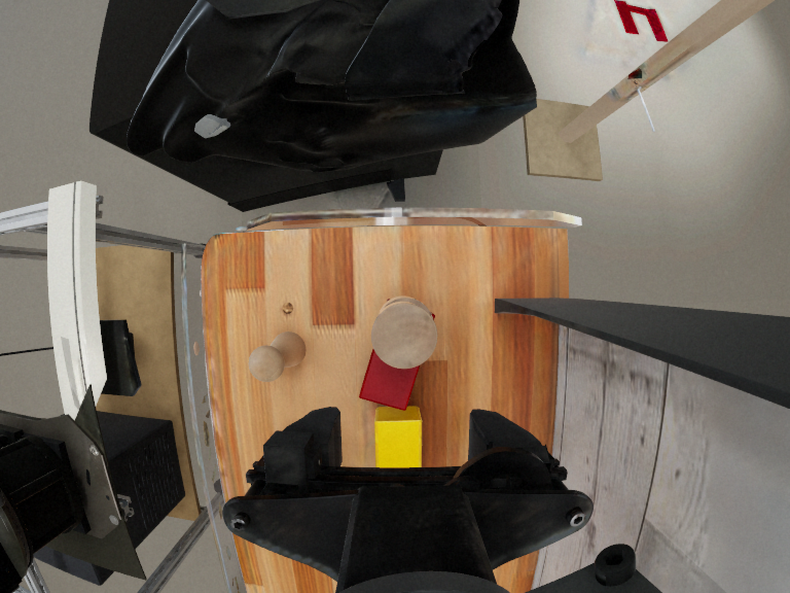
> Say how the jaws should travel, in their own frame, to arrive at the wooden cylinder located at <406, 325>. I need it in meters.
The fingertips need to go 0.001 m to the right, 0.044 m up and 0.015 m forward.
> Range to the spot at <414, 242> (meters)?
Approximately 0.260 m.
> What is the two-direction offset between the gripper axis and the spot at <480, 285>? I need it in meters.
The sideways and vertical offset from the gripper's axis to the spot at <480, 285> is 0.053 m to the right and 0.059 m up.
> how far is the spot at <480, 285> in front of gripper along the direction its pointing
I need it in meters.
0.107 m or so.
